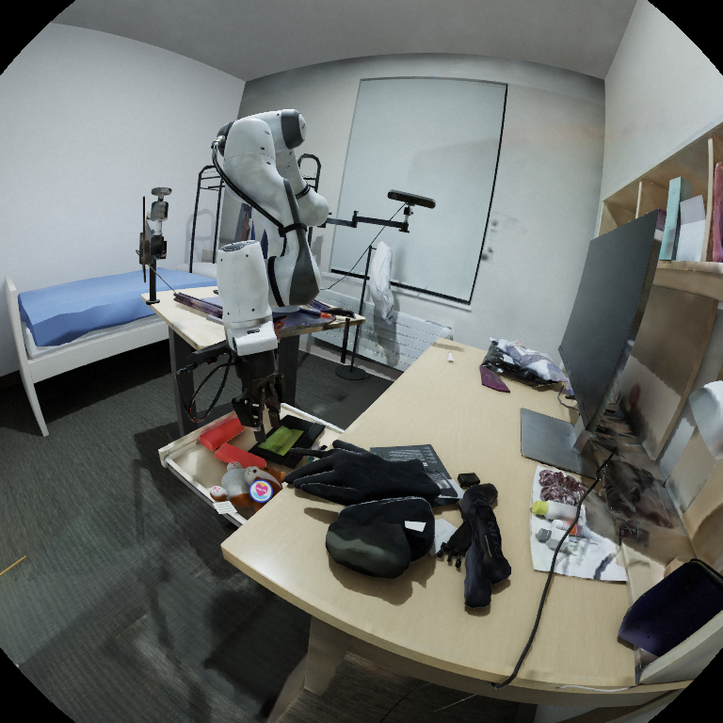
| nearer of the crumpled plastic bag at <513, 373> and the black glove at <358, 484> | the black glove |
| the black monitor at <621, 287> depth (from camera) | 0.392 m |
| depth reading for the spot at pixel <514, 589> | 0.302 m |
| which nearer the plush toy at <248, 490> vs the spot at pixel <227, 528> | the plush toy at <248, 490> |
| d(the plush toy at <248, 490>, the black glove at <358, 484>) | 0.191 m |
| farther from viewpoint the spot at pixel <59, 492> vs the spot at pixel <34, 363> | the spot at pixel <34, 363> |
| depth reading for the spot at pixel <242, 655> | 0.622 m |
